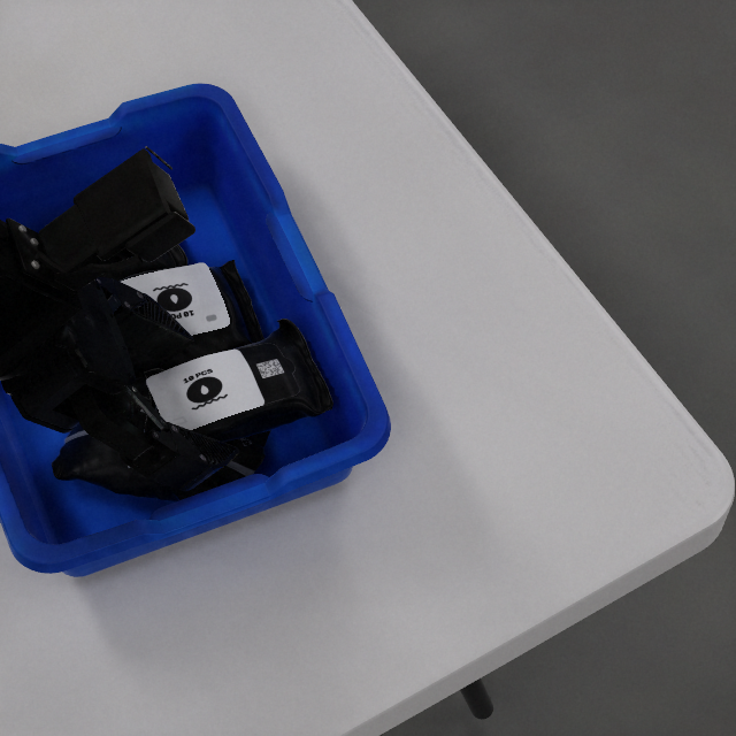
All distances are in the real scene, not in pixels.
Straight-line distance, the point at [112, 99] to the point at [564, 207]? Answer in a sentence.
The distance separating the point at [112, 99] and the point at [564, 207] is roughly 1.019 m.
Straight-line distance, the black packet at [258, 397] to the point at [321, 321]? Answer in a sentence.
The distance separating the black packet at [258, 397] and the point at [321, 321] is roughly 0.065 m.
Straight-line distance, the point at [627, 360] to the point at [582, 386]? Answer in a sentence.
The distance separating the point at [627, 360] and the point at [582, 386] is roughly 0.038 m.
